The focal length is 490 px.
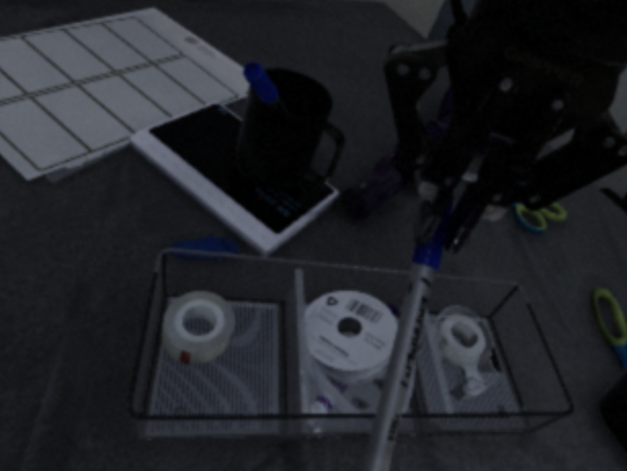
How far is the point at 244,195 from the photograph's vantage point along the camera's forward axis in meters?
0.50

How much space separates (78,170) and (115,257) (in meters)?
0.11

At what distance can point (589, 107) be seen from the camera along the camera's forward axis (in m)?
0.21

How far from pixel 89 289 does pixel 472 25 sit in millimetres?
352

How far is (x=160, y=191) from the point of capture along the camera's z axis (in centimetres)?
50.2

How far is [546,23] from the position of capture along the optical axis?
169 millimetres

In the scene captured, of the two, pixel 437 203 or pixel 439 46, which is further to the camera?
pixel 437 203

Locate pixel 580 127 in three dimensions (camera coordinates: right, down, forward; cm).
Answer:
(13.7, -5.6, 23.2)

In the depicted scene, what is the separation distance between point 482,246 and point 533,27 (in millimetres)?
430

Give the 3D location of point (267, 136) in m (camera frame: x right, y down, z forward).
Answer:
(-0.042, -0.096, 0.455)

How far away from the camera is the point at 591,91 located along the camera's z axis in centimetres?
20.4

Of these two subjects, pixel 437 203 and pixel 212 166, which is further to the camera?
pixel 212 166

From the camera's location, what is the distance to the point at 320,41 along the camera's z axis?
2.638 ft

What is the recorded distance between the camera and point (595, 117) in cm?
21.7

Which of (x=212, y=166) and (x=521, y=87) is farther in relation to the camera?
(x=212, y=166)

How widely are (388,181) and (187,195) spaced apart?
216 millimetres

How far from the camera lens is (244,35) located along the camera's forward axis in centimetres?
74.6
